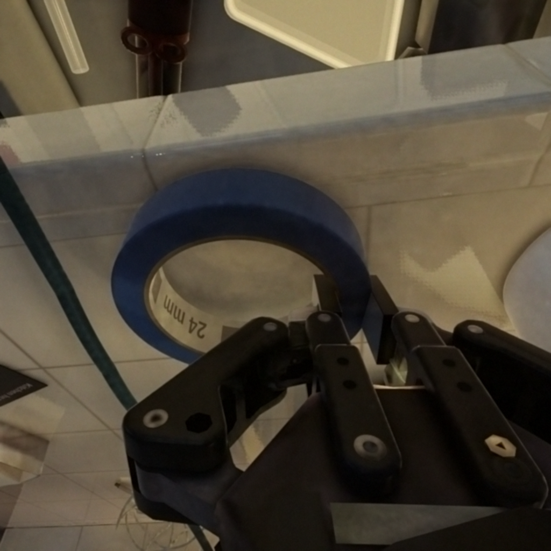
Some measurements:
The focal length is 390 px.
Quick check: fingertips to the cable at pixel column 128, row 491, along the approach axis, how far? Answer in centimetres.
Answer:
The gripper's remaining advance to be level with the cable at pixel column 128, row 491 is 17.5 centimetres.
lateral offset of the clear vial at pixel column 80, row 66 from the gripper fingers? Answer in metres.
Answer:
The side-to-side move that centers the gripper on the clear vial at pixel column 80, row 66 is 0.172 metres left.
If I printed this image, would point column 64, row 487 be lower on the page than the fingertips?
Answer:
Yes.
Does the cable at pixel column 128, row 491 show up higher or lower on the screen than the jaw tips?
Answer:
In the camera image, the cable at pixel column 128, row 491 appears lower than the jaw tips.
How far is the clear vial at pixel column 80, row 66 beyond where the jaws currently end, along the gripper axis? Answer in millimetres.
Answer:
In the gripper's forward direction, the gap from the tips to the clear vial at pixel column 80, row 66 measures 164 millimetres.
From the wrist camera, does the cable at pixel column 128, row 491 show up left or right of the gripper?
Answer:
Horizontally, the cable at pixel column 128, row 491 is offset from the gripper to the left.
